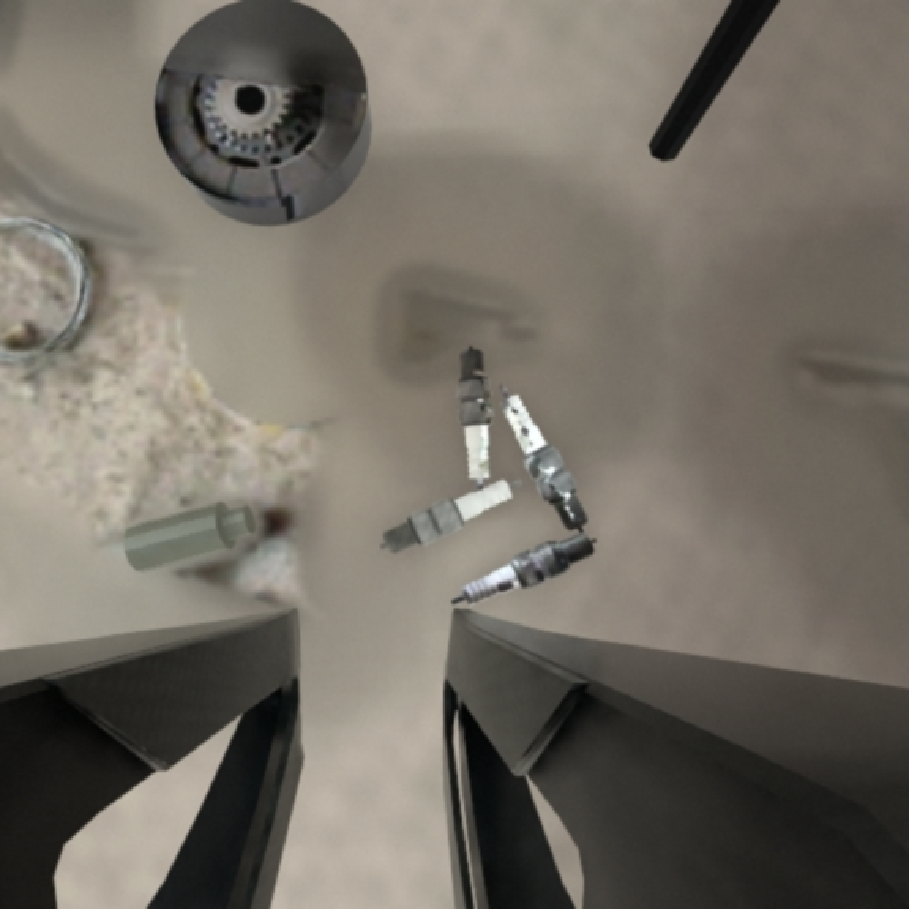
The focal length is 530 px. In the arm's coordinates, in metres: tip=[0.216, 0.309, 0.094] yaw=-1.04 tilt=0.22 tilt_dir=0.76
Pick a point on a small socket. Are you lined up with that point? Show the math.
Small socket: pixel (161, 548)
Spot straight below the gripper: (410, 538)
Error right in the image ≈ -0.127 m
Error up in the image ≈ -0.004 m
Image right, in the arm's axes = (cos(yaw), sin(yaw)) = (cos(-1.04), sin(-1.04)) = (0.506, -0.862)
Image up, in the arm's axes = (-sin(yaw), cos(yaw)) = (0.862, 0.506)
Move = error right · image right + error up · image up = -0.127 · (0.506, -0.862) + (-0.004) · (0.862, 0.506) = (-0.068, 0.107) m
New position = tip + move = (0.216, 0.309) + (-0.068, 0.107) = (0.148, 0.416) m
Distance to move = √((-0.068)² + 0.107²) = 0.127 m
Lined up (within 0.02 m)? 0.127 ≥ 0.02, so no
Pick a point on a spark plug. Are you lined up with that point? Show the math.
Spark plug: pixel (477, 396)
Spot straight below the gripper: (410, 538)
Error right in the image ≈ 0.035 m
Error up in the image ≈ 0.073 m
Image right, in the arm's axes = (cos(yaw), sin(yaw)) = (cos(-1.04), sin(-1.04)) = (0.506, -0.862)
Image up, in the arm's axes = (-sin(yaw), cos(yaw)) = (0.862, 0.506)
Move = error right · image right + error up · image up = 0.035 · (0.506, -0.862) + 0.073 · (0.862, 0.506) = (0.081, 0.007) m
New position = tip + move = (0.216, 0.309) + (0.081, 0.007) = (0.297, 0.316) m
Distance to move = √(0.081² + 0.007²) = 0.081 m
Lined up (within 0.02 m)? 0.081 ≥ 0.02, so no
